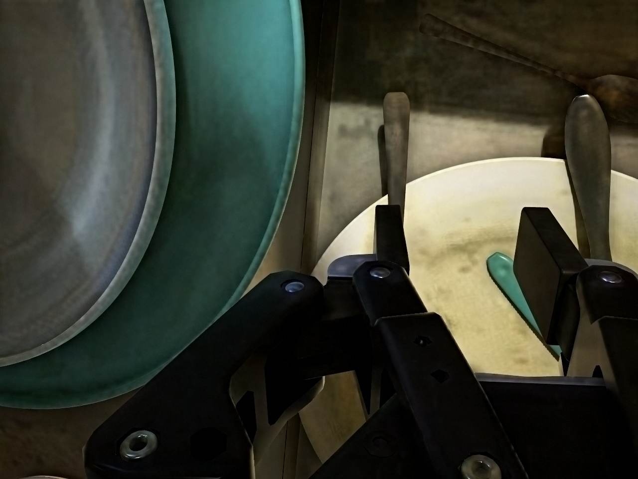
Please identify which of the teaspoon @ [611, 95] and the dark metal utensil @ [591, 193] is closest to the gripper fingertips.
the dark metal utensil
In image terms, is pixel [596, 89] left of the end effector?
no
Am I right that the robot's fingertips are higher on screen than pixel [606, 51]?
no
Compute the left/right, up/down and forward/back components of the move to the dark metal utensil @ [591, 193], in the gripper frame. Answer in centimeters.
9.2 cm to the right; 3.8 cm down; 12.9 cm forward
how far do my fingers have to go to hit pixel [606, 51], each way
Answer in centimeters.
10.1 cm to the right; 2.5 cm up; 17.1 cm forward
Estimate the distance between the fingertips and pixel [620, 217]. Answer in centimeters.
approximately 17.9 cm
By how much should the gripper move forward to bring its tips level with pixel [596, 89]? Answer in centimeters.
approximately 16.4 cm
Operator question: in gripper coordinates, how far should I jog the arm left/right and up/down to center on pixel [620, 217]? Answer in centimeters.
11.0 cm to the right; 5.2 cm down
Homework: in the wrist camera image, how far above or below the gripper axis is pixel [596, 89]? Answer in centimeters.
0.7 cm up
